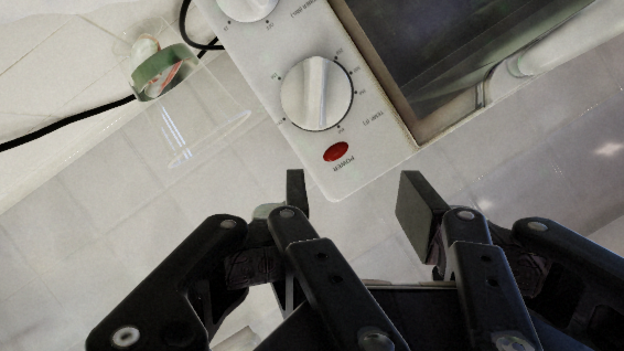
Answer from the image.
Aligning the TCP with the clear plastic cup located at column 180, row 82 requires a shift to the left.
Aligning the TCP with pixel column 495, row 65 requires a shift to the right.
Aligning the TCP with pixel column 512, row 66 requires a shift to the right.
Aligning the TCP with pixel column 51, row 30 requires a shift to the left.
Moving straight along its axis, the tool tip reaches the level of the clear plastic cup located at column 180, row 82 after 6.9 inches.
Along where the gripper points, the separation between its tips and pixel column 512, row 66 is 3.2 inches.
In my own camera frame, to point at pixel column 51, row 30 I have to go up.
In the wrist camera image, the vertical offset of the clear plastic cup located at column 180, row 82 from the gripper's pointing line is 0.4 inches up.
